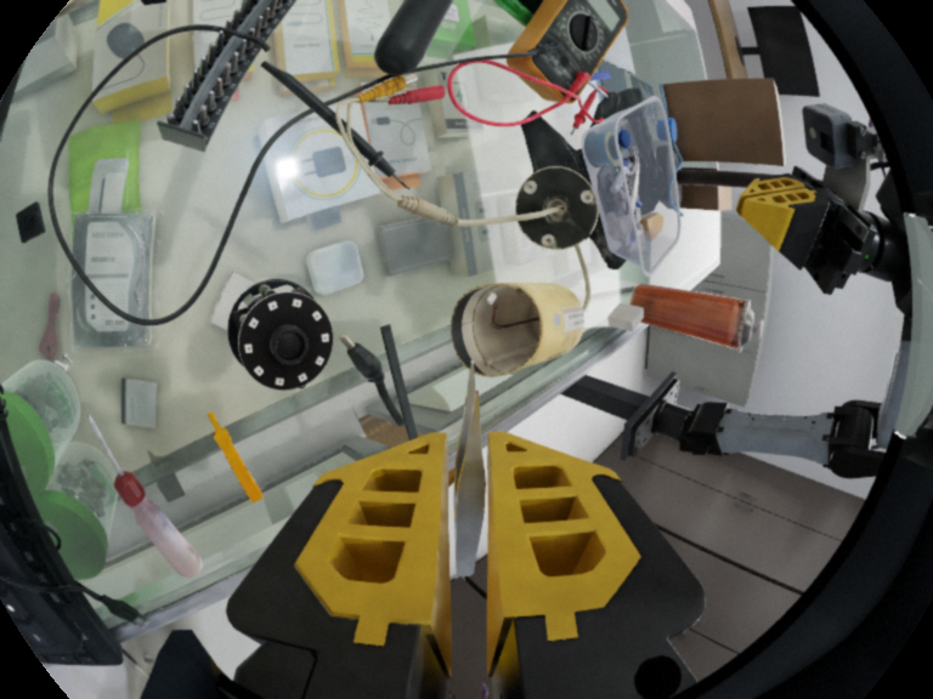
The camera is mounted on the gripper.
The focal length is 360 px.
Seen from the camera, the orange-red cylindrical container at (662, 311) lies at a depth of 42 cm.
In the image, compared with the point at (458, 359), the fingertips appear lower.
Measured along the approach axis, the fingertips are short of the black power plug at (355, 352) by 11 cm.
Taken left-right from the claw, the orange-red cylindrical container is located 25 cm to the right.
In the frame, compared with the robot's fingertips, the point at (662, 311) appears higher.
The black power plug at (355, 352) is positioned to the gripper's left.
